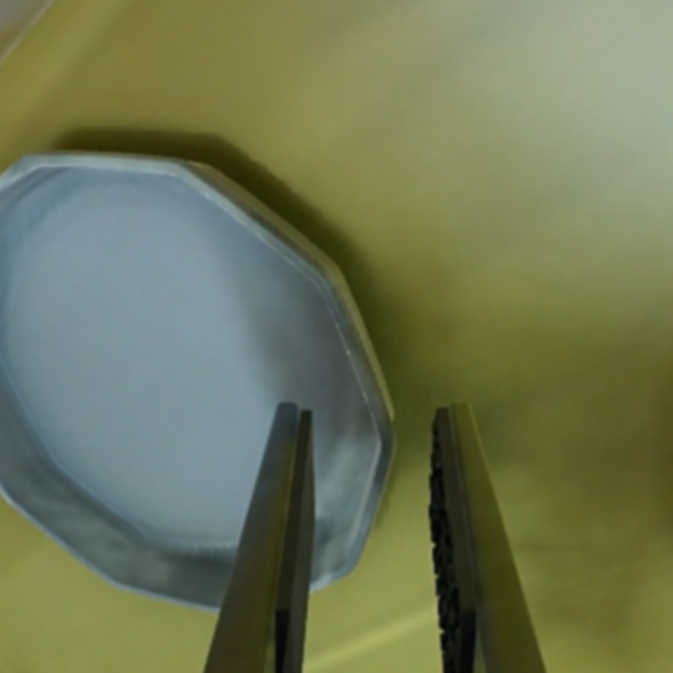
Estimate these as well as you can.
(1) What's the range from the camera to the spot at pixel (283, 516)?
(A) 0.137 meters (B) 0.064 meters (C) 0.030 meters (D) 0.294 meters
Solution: A
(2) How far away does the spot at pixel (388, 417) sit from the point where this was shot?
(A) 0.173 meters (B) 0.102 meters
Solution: A
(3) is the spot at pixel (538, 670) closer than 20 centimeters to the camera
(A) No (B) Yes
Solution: B
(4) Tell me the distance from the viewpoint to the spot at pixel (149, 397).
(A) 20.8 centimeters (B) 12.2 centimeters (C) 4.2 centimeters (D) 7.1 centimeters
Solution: A
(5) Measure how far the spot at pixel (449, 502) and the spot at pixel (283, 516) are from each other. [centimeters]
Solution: 2.5 centimeters
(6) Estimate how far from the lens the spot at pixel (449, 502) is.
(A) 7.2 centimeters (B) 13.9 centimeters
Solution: B
